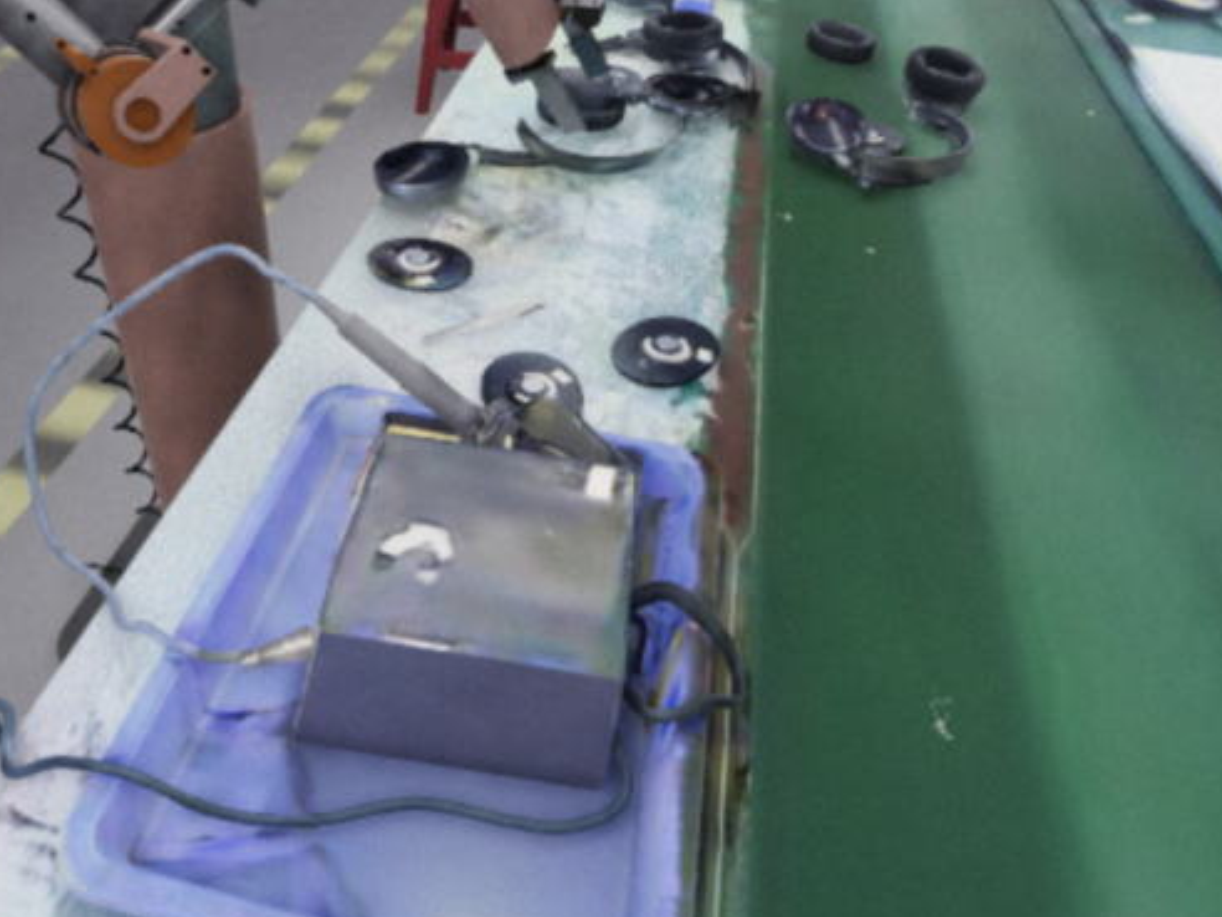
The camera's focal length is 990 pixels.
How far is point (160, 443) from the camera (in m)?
1.150
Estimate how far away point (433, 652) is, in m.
0.458
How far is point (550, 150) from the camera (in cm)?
101.6
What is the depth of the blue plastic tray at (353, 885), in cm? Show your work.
Actual size ~ 29.2 cm
Edge pixels: (57, 839), (695, 883)
Size in pixels = sqrt((695 - 57)**2 + (883 - 839)**2) = 640 px
Depth = focal length * actual size / size in pixels = 990 * 29.2 / 640 = 45.2 cm
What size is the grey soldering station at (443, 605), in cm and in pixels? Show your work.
Actual size ~ 16.9 cm
Edge pixels: (418, 762), (470, 442)
Size in pixels = sqrt((470 - 418)**2 + (762 - 442)**2) = 324 px
